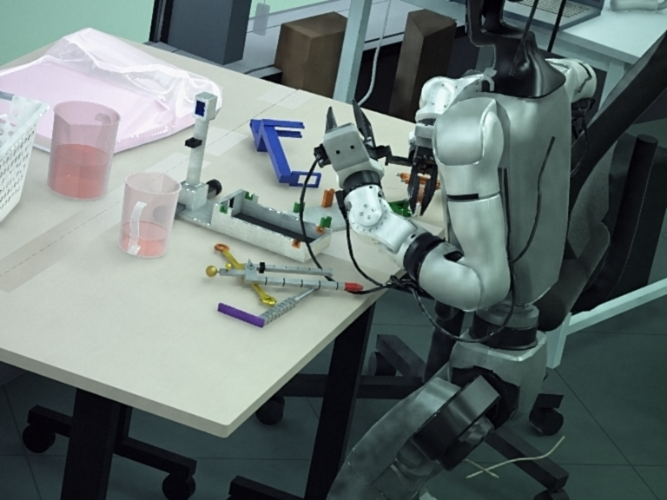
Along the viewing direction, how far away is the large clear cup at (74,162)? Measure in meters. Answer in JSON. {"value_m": 3.12}
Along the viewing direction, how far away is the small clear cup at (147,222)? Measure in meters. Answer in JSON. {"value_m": 2.98}
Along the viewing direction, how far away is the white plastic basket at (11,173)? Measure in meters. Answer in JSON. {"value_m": 3.00}
